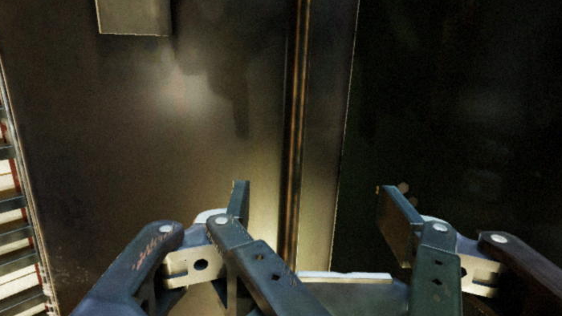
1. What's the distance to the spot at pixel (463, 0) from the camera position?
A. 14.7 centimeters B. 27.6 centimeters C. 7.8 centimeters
A. 14.7 centimeters
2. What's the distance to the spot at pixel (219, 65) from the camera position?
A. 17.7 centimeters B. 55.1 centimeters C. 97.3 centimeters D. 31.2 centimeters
A. 17.7 centimeters
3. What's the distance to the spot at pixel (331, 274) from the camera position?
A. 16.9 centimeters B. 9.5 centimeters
B. 9.5 centimeters
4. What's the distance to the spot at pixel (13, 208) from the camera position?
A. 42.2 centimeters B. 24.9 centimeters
B. 24.9 centimeters
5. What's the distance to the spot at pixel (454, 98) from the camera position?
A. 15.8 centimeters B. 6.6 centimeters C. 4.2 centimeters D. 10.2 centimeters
A. 15.8 centimeters
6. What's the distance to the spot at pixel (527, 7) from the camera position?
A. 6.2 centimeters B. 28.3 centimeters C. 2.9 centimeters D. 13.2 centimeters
D. 13.2 centimeters
